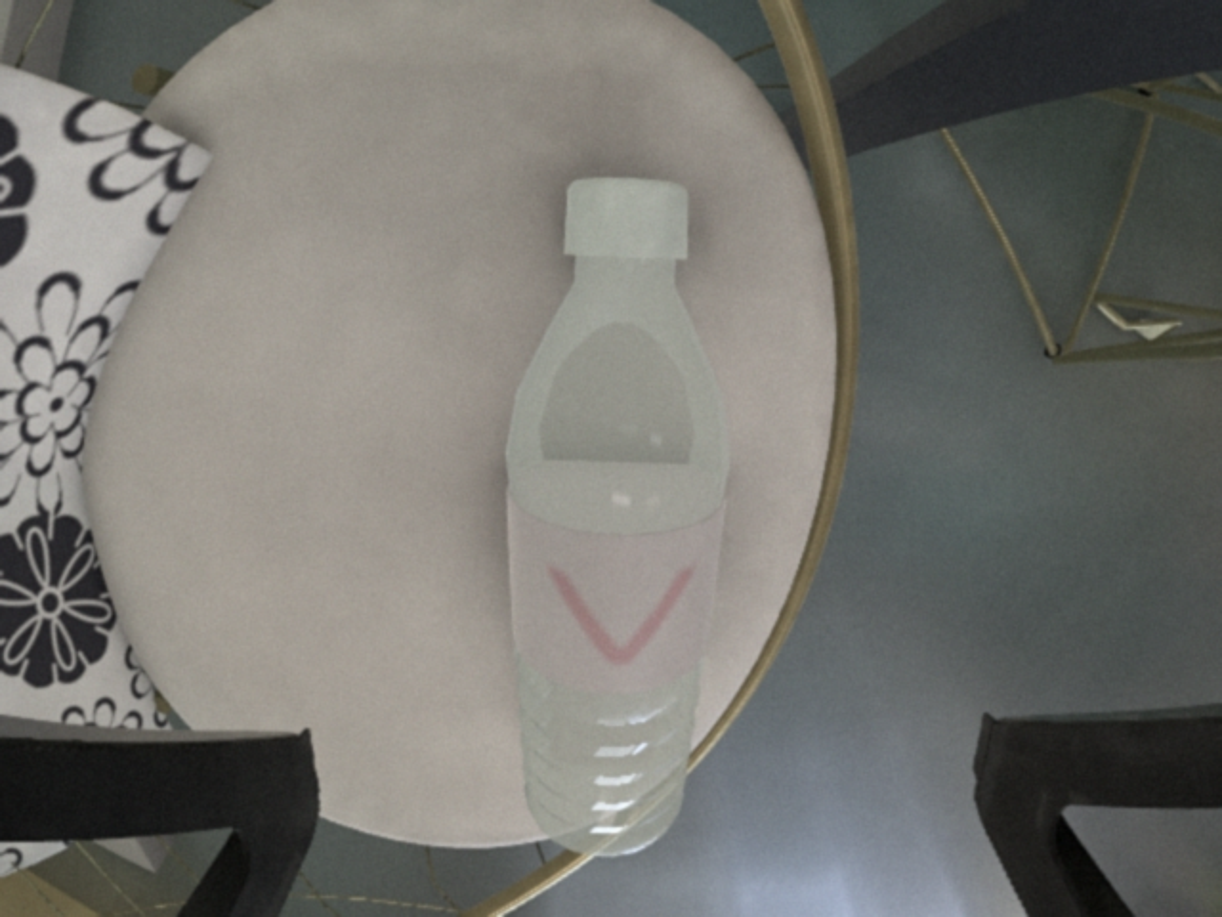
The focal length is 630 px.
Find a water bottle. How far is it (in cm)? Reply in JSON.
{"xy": [600, 631], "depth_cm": 16.6}
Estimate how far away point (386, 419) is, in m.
0.201
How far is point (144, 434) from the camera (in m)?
0.205
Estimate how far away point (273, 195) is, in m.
0.175
